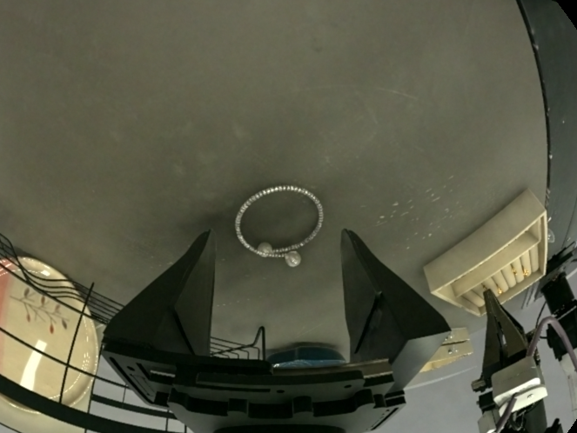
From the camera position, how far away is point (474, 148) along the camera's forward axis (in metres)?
0.124

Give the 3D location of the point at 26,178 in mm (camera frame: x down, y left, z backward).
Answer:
(-33, 208, -116)

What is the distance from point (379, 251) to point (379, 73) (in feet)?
0.463

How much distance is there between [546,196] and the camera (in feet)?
0.513

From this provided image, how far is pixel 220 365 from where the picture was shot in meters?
0.062

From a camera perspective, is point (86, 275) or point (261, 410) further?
point (86, 275)

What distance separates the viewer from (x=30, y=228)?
156 millimetres

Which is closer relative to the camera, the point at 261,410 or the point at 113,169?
the point at 261,410

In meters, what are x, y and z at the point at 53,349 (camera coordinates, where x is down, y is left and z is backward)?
(0.167, 0.293, -0.176)

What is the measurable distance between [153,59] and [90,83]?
0.133 feet

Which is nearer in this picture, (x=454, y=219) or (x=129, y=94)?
(x=129, y=94)

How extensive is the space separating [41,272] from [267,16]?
360 mm

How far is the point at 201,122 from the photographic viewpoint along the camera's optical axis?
112 mm

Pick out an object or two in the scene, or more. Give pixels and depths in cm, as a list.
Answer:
- silver bracelet (290, 257): 16.9 cm
- beige jewelry box (455, 368): 42.9 cm
- beige jewelry tray (454, 268): 18.6 cm

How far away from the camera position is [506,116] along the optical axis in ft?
0.344

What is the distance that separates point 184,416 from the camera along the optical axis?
0.060 metres

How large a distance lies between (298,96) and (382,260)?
15.7 centimetres

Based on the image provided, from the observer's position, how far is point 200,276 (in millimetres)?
110
